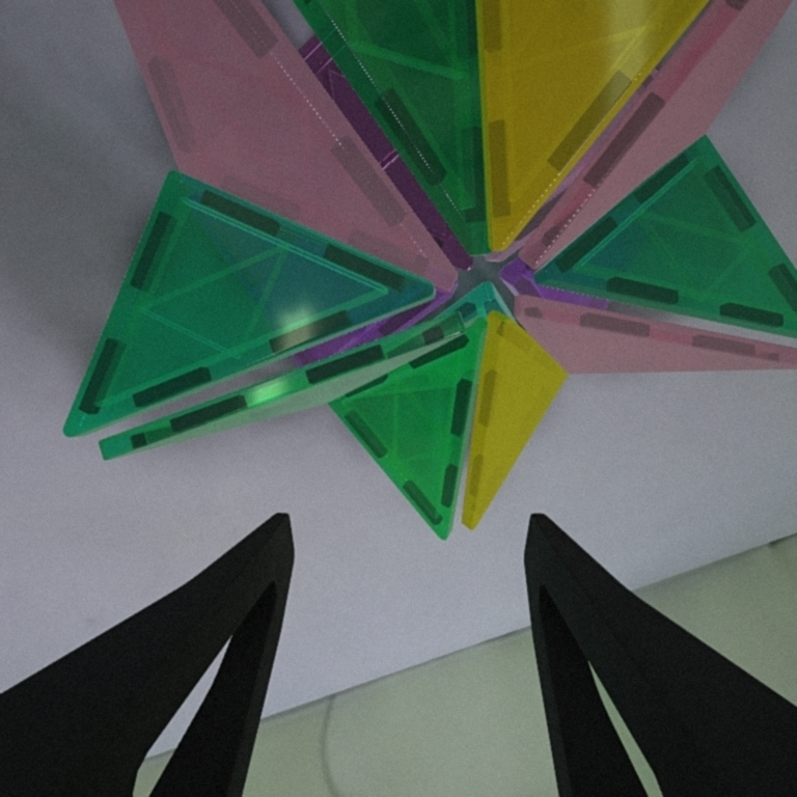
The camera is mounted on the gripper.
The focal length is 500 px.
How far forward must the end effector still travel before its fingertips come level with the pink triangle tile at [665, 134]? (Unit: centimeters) 4.6 cm.
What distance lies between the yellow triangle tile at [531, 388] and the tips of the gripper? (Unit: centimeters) 7.1 cm.
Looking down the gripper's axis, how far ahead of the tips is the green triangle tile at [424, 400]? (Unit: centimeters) 4.0 cm.
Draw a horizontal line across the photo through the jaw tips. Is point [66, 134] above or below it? Above.
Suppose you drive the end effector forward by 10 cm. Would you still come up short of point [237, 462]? Nope.
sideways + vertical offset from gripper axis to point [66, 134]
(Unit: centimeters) Left: 8.3 cm, up: 8.0 cm.
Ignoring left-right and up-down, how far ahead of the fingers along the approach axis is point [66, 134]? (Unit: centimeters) 4.4 cm.
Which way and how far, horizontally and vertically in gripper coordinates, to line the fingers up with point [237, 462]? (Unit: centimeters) Left: 6.7 cm, down: 3.2 cm.
